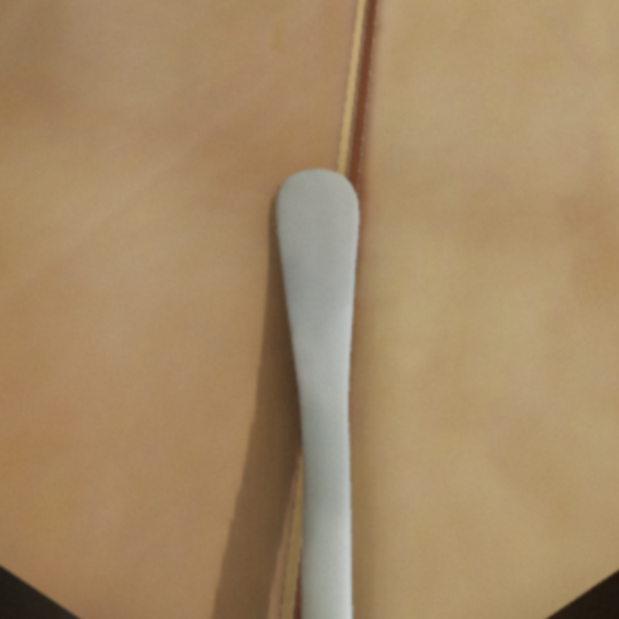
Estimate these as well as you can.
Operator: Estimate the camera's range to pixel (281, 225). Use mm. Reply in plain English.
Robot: Pixel (281, 225) is at a depth of 122 millimeters.
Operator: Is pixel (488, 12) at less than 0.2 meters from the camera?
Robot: yep
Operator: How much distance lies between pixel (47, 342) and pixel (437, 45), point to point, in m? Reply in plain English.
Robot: In the real scene, pixel (47, 342) and pixel (437, 45) are separated by 0.103 meters, point to point.
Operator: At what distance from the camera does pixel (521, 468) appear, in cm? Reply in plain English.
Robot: In this image, the depth of pixel (521, 468) is roughly 9.7 centimeters.
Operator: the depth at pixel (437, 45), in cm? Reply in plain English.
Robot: From where the picture was taken, pixel (437, 45) is about 15.7 centimeters away.
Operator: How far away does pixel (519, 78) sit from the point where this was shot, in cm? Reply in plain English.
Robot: The estimated depth of pixel (519, 78) from the camera is 15.1 centimeters.
